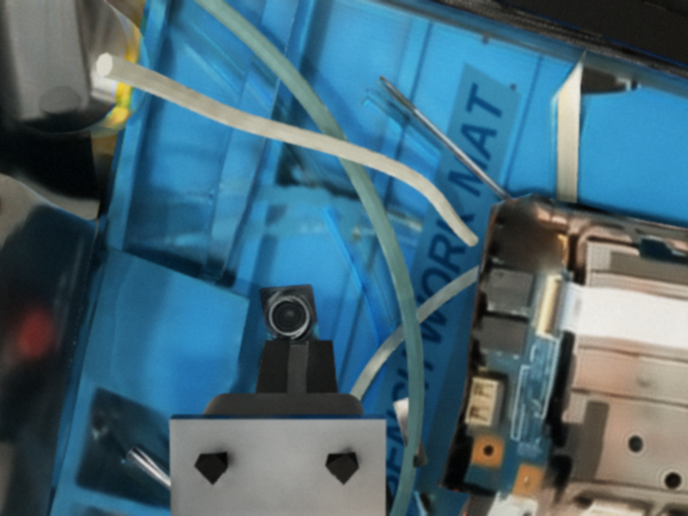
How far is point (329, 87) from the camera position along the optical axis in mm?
202

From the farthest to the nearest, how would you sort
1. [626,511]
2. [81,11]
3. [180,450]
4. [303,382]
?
[626,511] → [81,11] → [303,382] → [180,450]

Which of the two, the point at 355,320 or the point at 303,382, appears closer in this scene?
the point at 303,382

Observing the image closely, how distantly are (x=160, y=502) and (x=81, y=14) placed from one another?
6.17 inches

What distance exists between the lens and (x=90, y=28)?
0.568 ft

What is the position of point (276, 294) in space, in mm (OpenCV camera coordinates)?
(-22, 12, 209)

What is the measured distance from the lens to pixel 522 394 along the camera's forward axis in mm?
187

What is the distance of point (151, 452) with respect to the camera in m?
0.209

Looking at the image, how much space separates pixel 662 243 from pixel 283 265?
11.6 cm

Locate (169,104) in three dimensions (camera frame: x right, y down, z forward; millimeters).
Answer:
(-56, -49, 201)

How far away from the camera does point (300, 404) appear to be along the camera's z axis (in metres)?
0.090

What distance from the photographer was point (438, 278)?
212mm

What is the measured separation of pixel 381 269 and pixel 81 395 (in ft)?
0.350

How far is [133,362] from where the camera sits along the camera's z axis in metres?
0.201

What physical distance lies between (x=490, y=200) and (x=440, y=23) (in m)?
0.058

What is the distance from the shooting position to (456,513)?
0.735ft

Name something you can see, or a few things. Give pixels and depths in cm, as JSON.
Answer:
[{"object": "cream ribbon strip", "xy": [563, 174], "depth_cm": 20.7}, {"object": "grey-green cable", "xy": [416, 429], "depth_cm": 21.2}, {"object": "thin metal screwdriver", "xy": [431, 129], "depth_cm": 20.2}]

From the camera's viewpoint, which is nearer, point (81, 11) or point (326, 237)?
point (81, 11)
